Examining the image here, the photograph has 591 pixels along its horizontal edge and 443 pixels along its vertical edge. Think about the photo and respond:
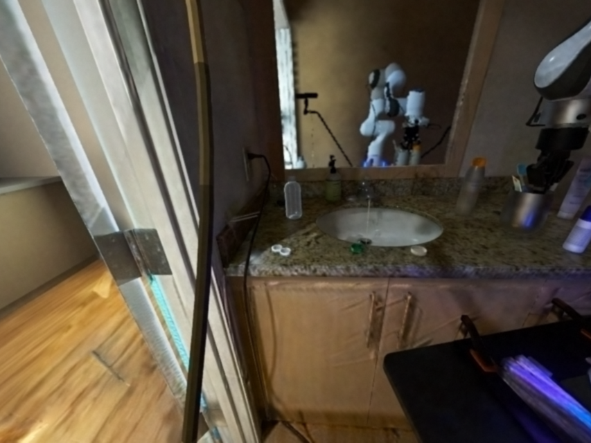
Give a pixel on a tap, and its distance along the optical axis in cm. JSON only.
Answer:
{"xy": [363, 192], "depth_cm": 88.2}

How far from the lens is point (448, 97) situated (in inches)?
32.17

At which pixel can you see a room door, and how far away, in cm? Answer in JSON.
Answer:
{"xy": [53, 115], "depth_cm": 35.9}

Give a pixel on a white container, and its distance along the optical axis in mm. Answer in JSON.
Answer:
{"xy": [580, 239], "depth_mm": 499}

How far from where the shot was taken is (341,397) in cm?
78.8

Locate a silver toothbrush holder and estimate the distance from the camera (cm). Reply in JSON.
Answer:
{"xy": [531, 210], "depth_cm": 49.9}

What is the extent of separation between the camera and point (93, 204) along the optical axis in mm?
420

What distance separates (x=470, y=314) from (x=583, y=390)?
0.291 meters

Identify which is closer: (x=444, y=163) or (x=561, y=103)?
(x=561, y=103)

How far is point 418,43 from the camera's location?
76.0 centimetres

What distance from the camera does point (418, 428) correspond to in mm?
323

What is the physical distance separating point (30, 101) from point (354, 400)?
1156 millimetres

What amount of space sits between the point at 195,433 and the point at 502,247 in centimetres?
76.3

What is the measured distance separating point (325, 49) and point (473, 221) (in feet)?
2.686

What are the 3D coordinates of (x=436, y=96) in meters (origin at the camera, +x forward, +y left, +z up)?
(0.820, -0.557, 0.493)

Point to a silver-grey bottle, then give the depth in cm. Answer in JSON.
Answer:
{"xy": [466, 195], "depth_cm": 71.7}

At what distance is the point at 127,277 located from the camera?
49.2 centimetres

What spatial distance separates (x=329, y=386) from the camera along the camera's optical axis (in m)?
0.768

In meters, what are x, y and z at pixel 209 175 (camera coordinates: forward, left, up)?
(0.069, 0.027, 0.015)

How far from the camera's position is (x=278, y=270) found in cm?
54.5

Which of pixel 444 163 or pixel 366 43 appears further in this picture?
pixel 444 163

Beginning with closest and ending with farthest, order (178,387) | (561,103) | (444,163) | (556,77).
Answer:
1. (556,77)
2. (561,103)
3. (178,387)
4. (444,163)
